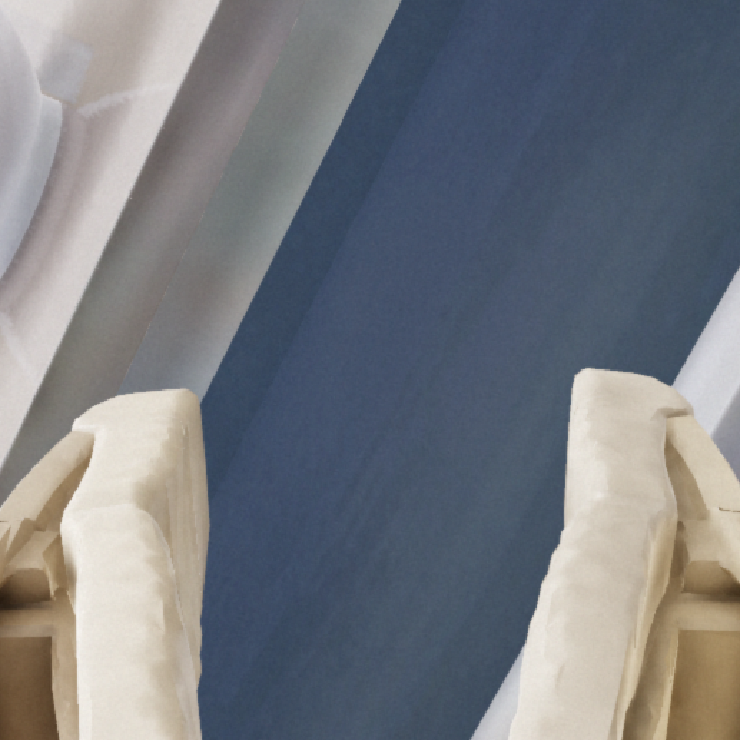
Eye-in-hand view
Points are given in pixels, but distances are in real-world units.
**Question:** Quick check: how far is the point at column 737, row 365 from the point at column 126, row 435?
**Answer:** about 15.3 cm

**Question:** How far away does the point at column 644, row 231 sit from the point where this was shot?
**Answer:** about 48.0 cm

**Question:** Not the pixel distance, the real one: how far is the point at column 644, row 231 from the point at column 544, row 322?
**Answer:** about 6.2 cm

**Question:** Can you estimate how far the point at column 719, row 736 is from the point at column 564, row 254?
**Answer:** about 41.3 cm

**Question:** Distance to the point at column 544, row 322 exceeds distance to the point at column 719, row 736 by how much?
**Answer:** about 39.6 cm

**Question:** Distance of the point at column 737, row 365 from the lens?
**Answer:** about 25.2 cm

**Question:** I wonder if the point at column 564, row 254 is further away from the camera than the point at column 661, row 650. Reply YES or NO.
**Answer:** YES

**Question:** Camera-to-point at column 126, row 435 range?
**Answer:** about 14.2 cm

